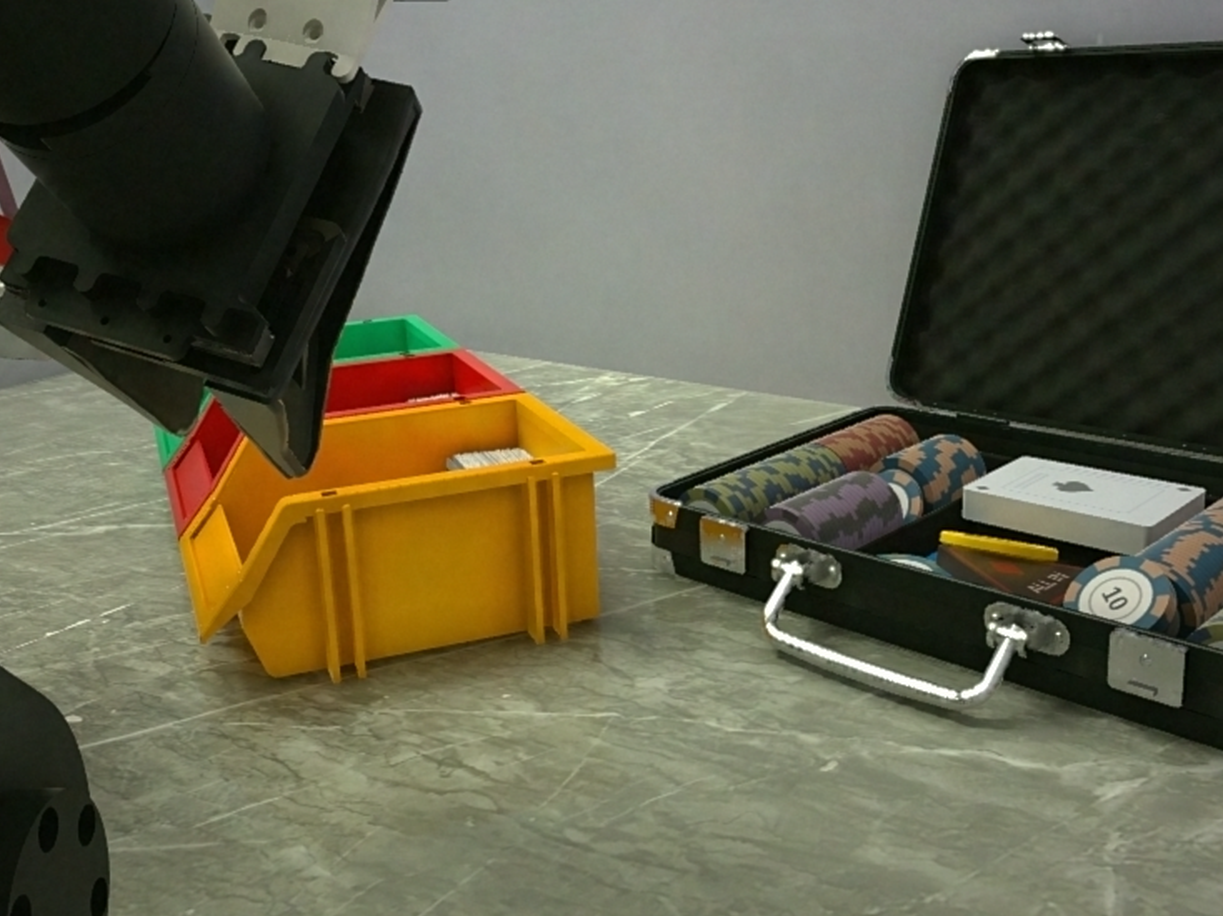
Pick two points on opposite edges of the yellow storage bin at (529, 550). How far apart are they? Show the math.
Actual size ≈ 18.0 cm
Edges: (186, 579), (594, 500)
Size in the image = √((594 − 186)² + (579 − 500)²) = 416 px
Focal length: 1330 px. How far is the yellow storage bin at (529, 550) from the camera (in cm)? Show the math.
Distance = focal length × actual size ÷ size in the image = 1330 × 18.0 ÷ 416 = 57.5 cm
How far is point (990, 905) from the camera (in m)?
0.38
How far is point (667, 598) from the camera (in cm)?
61.0
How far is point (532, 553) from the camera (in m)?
0.56
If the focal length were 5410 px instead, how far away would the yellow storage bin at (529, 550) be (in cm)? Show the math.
Distance = focal length × actual size ÷ size in the image = 5410 × 18.0 ÷ 416 = 234.1 cm
